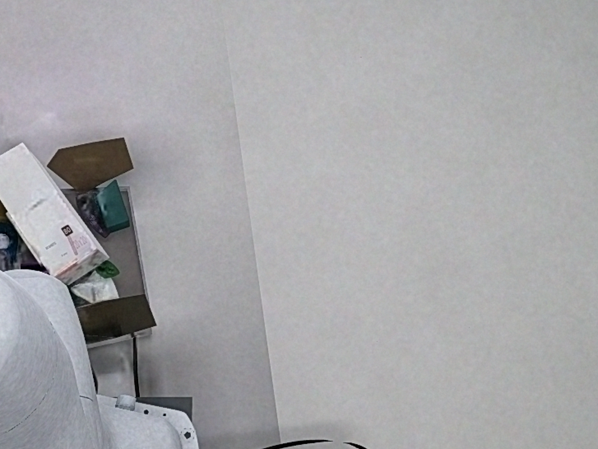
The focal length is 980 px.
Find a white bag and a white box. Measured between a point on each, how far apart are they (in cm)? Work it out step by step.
White bag: pixel (98, 288), depth ≈ 171.4 cm
White box: pixel (68, 263), depth ≈ 166.9 cm
Difference in the image plane ≈ 6.5 cm
Depth difference = 171.4 - 166.9 = 4.5 cm
Distance = √(difference in the image plane² + depth difference²) = √(6.5² + 4.5²) = 7.9 cm
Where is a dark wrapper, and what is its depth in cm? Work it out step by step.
Pixel: (96, 221)
Opposite edges: (83, 193), (102, 237)
Size in the image = √((102 - 83)² + (237 - 193)²) = 48 px
Actual size ≈ 9.2 cm
Distance = focal length × actual size / size in the image = 980 × 9.2 / 48 = 187.8 cm
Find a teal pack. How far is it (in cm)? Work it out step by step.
Pixel: (111, 204)
Opposite edges: (105, 187), (119, 230)
Size in the image = √((119 - 105)² + (230 - 187)²) = 45 px
Actual size ≈ 8.3 cm
Distance = focal length × actual size / size in the image = 980 × 8.3 / 45 = 180.8 cm
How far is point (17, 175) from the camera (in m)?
1.727
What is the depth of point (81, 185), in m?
1.837
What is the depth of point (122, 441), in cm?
106.2
